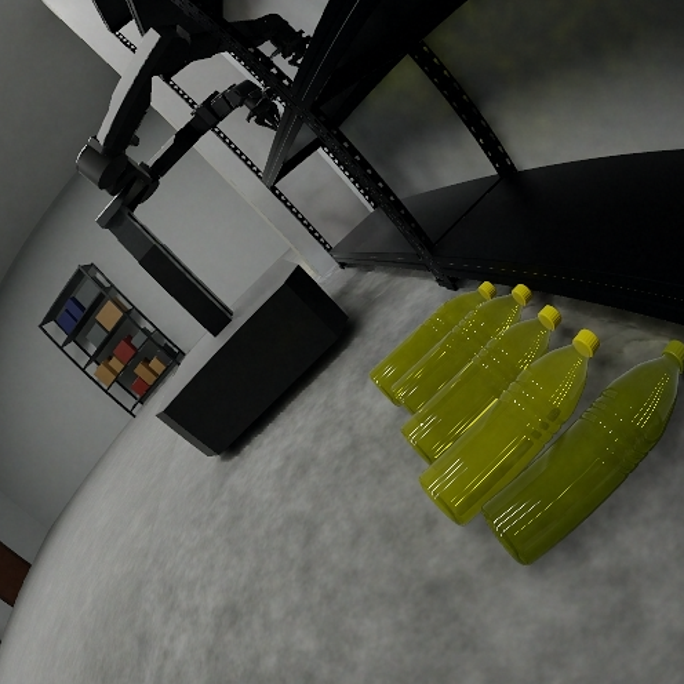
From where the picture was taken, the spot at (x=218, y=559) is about twenty-five inches away.
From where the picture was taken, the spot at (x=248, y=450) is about thirty-seven inches away.
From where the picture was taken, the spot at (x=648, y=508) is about nine inches away.
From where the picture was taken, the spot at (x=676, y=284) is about ten inches away.
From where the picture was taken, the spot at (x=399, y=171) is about forty-nine inches away.
